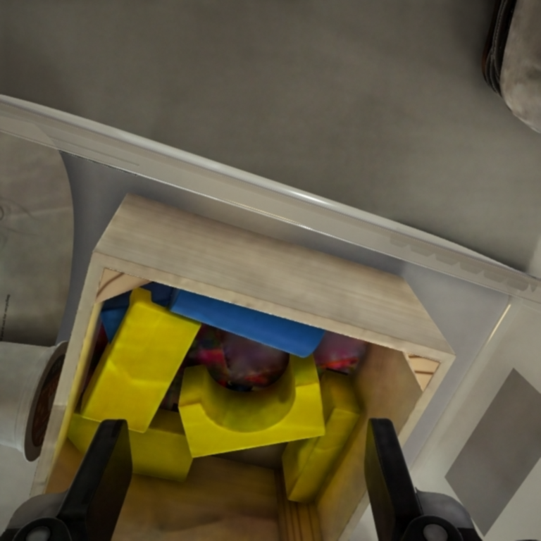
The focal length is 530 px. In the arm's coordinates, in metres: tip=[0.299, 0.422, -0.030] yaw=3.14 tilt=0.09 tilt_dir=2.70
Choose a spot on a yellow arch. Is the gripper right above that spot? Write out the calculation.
Yellow arch: pixel (241, 420)
Going straight down, the gripper lands at: (243, 336)
Gap right in the picture ≈ -0.002 m
Gap up in the picture ≈ -0.045 m
Picture right, in the arm's axes = (cos(yaw), sin(yaw)) = (cos(3.14), sin(3.14)) = (-1.000, 0.002)
Picture up, in the arm's axes = (-sin(yaw), cos(yaw)) = (-0.002, -1.000)
Move = gap right × picture right + gap up × picture up = -0.002 × (-1.000, 0.002) + (-0.045) × (-0.002, -1.000) = (0.002, 0.045) m
New position = tip + move = (0.299, 0.422) + (0.002, 0.045) = (0.301, 0.467) m
Distance to move = √(0.002² + 0.045²) = 0.045 m
Lined up (within 0.02 m)? 0.045 ≥ 0.02, so no
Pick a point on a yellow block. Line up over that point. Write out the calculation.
Yellow block: pixel (157, 356)
Going straight down, the gripper lands at: (243, 336)
Gap right in the picture ≈ -0.036 m
Gap up in the picture ≈ -0.009 m
Picture right, in the arm's axes = (cos(yaw), sin(yaw)) = (cos(3.14), sin(3.14)) = (-1.000, 0.002)
Picture up, in the arm's axes = (-sin(yaw), cos(yaw)) = (-0.002, -1.000)
Move = gap right × picture right + gap up × picture up = -0.036 × (-1.000, 0.002) + (-0.009) × (-0.002, -1.000) = (0.036, 0.009) m
New position = tip + move = (0.299, 0.422) + (0.036, 0.009) = (0.335, 0.431) m
Distance to move = √(0.036² + 0.009²) = 0.037 m
Lined up already (within 0.02 m)? 0.037 ≥ 0.02, so no
